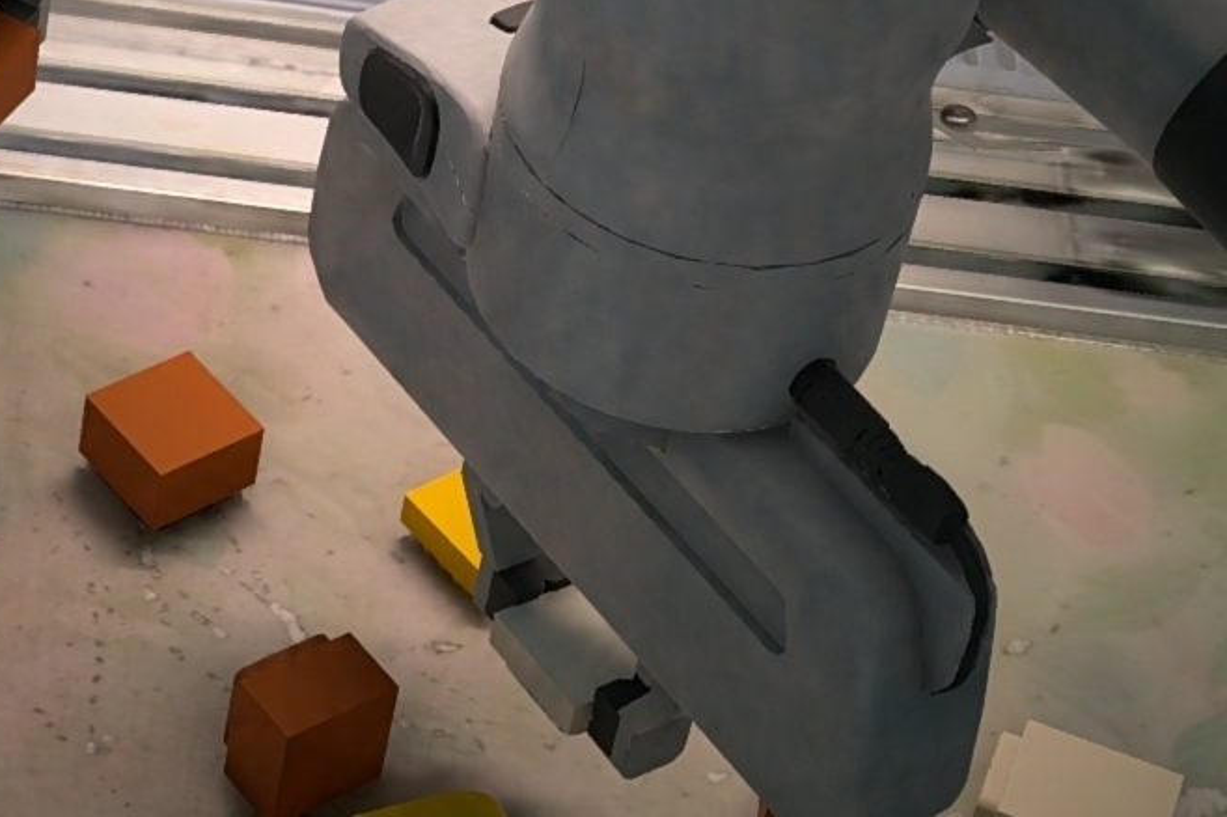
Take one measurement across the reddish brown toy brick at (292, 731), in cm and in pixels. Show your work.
Physical size ~ 4.6 cm
Edges: (224, 764), (395, 682)
Size in pixels = sqrt((395 - 224)**2 + (764 - 682)**2) = 190 px
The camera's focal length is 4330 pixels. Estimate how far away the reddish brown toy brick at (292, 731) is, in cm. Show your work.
Distance from the camera = focal length * physical size / size in pixels = 4330 * 4.6 / 190 = 104.8 cm
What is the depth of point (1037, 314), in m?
1.160
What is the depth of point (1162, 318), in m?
1.160
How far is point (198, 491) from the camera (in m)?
1.050
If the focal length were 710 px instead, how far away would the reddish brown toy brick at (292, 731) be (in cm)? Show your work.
Distance from the camera = focal length * physical size / size in pixels = 710 * 4.6 / 190 = 17.2 cm
